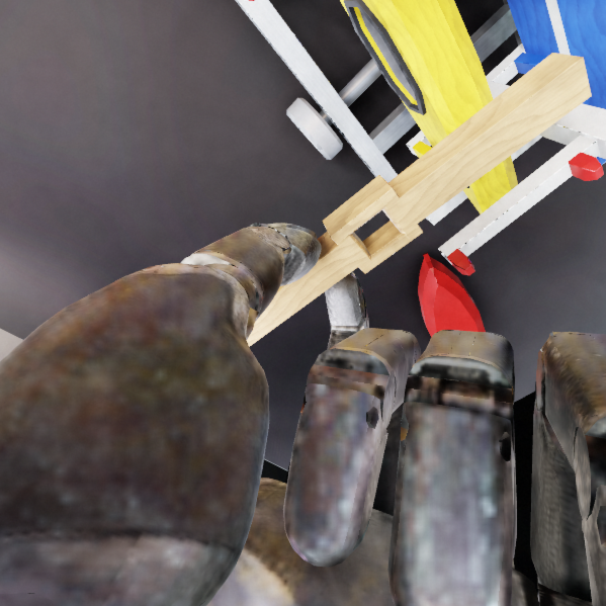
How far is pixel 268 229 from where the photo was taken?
4.35 inches

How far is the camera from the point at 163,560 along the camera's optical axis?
3.8 cm

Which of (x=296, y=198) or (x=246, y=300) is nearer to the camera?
(x=246, y=300)

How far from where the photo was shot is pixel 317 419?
0.213 feet

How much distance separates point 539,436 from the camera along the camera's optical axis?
7.0 centimetres

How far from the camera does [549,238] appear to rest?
0.407 m

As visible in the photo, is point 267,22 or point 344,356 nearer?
point 344,356

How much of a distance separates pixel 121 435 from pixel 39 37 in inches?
9.91

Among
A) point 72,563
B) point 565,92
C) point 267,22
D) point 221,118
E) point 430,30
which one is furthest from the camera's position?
point 221,118

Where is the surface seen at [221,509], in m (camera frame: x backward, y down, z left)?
(-0.043, 0.023, 0.010)

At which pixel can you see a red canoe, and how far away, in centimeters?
(436, 304), 37.5 centimeters

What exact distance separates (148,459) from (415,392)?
39mm

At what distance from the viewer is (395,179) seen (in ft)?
0.423

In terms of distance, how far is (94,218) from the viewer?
0.257 metres

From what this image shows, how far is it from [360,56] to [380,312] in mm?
251

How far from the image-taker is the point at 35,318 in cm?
29.7

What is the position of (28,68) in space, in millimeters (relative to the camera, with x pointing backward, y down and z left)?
(-191, -136, 159)

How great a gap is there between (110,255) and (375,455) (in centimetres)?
27.9

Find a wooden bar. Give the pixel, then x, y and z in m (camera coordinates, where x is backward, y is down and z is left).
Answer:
(495, 136), at (-0.115, -0.053, -0.060)
